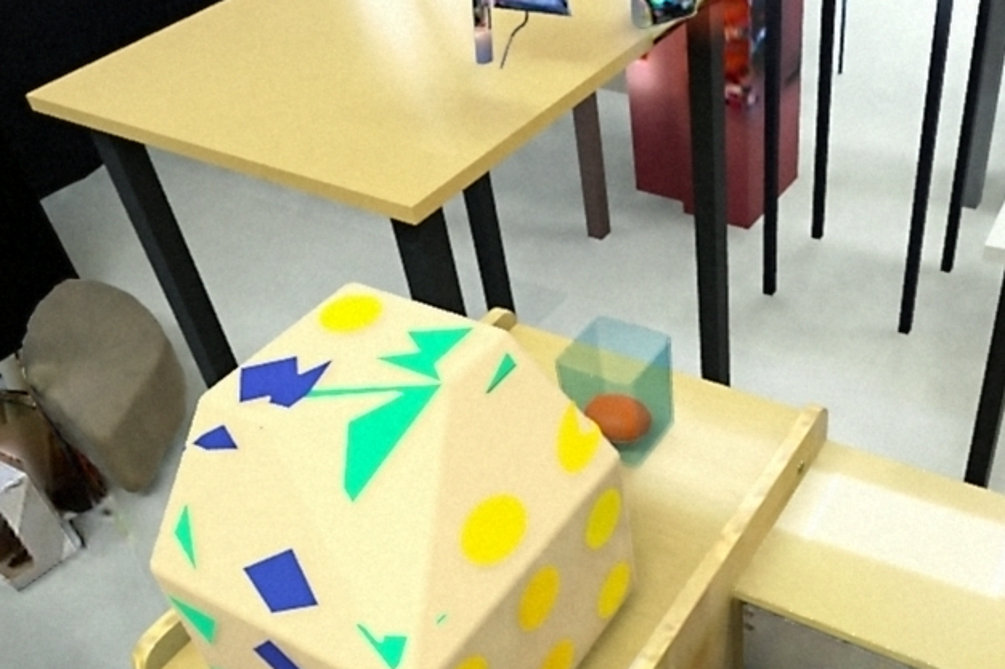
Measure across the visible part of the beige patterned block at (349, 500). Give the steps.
Real size ≈ 24.0 cm
Edges: (204, 396), (577, 665)
Size in the image = √((577 - 204)² + (665 - 396)²) = 460 px
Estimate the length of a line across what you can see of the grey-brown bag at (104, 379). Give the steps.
Real size ≈ 30.0 cm
Edges: (57, 431), (158, 323)
Size in the image = √((158 - 57)² + (431 - 323)²) = 148 px
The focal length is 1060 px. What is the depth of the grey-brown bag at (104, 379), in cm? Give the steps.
Distance from the camera = focal length · real size / size in the image = 1060 · 30.0 / 148 = 214.9 cm
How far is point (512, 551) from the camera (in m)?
0.516
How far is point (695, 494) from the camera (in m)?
0.708
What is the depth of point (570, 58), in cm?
142.3
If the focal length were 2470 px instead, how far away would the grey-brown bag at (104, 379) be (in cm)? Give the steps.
Distance from the camera = focal length · real size / size in the image = 2470 · 30.0 / 148 = 500.7 cm
